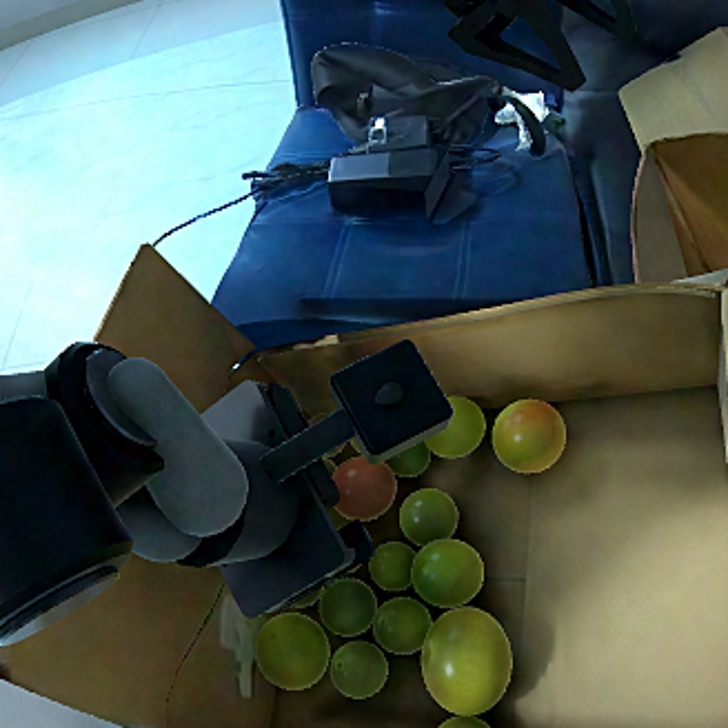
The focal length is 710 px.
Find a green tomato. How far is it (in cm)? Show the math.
Pixel: (440, 571)
Opposite edges: (411, 573), (483, 573)
Size in pixels = 483 - 411 = 72 px
Physical size: about 4.4 cm
Depth = focal length * physical size / size in pixels = 710 * 4.4 / 72 = 43.4 cm
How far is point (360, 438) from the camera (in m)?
0.299
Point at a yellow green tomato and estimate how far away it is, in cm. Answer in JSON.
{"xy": [449, 660], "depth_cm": 37.8}
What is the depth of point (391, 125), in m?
0.863
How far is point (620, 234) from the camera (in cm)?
84.3
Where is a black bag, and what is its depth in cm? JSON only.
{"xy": [400, 87], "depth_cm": 88.7}
